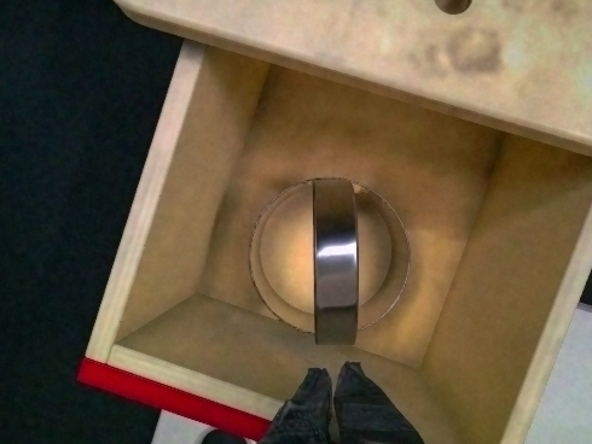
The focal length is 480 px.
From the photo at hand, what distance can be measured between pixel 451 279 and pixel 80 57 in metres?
0.186

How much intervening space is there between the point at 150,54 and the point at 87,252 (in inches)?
3.59

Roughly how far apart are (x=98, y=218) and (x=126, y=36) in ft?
0.263

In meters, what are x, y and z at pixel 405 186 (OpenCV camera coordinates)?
(0.046, -0.015, 0.200)

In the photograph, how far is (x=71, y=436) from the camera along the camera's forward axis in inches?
8.60

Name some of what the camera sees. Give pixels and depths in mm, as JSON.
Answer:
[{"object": "metal kitchenware", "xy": [329, 256], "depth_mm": 126}]

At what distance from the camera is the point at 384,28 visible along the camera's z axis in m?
0.104

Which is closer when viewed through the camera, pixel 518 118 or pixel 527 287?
pixel 518 118

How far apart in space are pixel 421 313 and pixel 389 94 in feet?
0.384

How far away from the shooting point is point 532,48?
103mm

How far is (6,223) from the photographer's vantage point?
218 millimetres

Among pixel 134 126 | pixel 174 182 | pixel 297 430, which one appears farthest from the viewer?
pixel 134 126

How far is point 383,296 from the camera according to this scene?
0.606ft

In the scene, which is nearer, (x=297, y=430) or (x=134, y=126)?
(x=297, y=430)

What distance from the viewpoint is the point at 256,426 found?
11.9cm

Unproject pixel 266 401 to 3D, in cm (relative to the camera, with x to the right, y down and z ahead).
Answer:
(-0.7, 4.5, 11.9)

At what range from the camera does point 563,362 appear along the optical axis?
20.5 centimetres

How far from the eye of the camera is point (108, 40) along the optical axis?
216 millimetres
